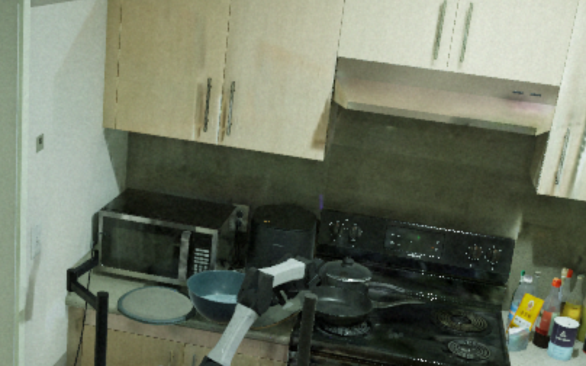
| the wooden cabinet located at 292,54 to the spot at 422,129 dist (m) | 0.6 |
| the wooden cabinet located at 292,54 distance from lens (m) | 3.1 |
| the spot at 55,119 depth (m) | 2.9 |
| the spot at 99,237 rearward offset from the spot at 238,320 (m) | 0.7 |
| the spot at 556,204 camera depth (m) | 3.4 |
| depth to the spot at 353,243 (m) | 3.4 |
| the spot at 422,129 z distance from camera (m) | 3.4 |
